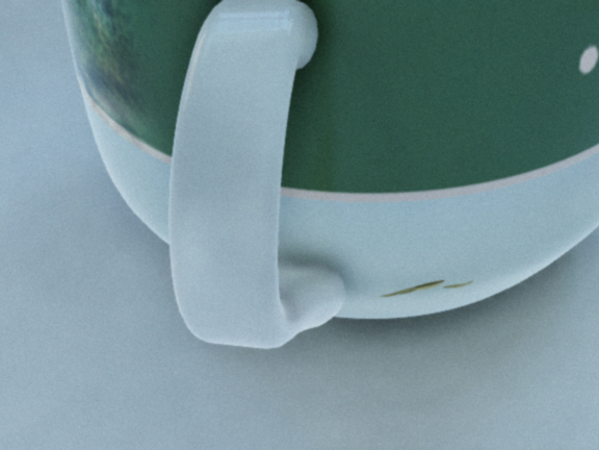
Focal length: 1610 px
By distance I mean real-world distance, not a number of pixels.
The straight-line distance between the point at (115, 277) and the point at (375, 281) is 0.065 meters.
From the lens, the point at (375, 281) is about 0.282 meters away.
In camera coordinates, the point at (266, 90) has a depth of 0.231 meters.
